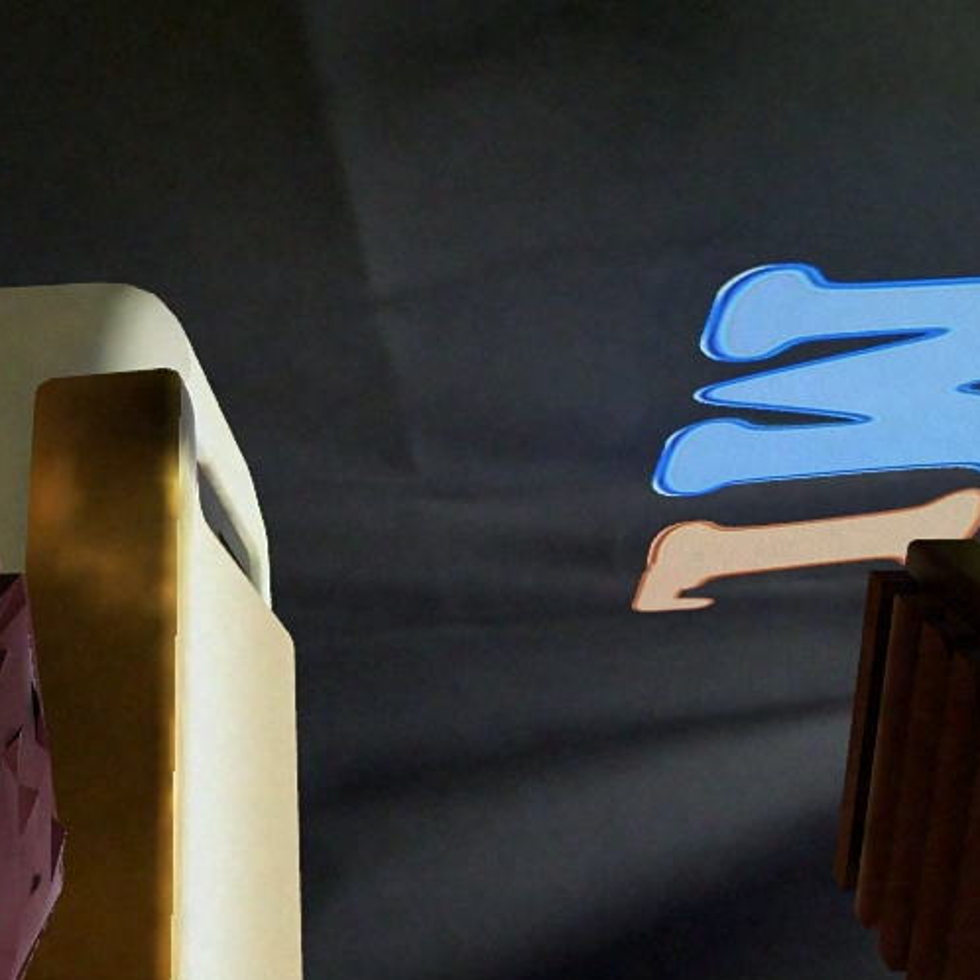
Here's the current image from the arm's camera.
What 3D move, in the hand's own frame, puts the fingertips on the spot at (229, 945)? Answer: Left 25 mm, down 66 mm, forward 72 mm.
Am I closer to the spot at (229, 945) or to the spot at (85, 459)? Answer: The spot at (85, 459).
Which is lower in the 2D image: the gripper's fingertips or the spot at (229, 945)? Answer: The spot at (229, 945).
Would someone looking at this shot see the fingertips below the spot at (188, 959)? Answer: No.
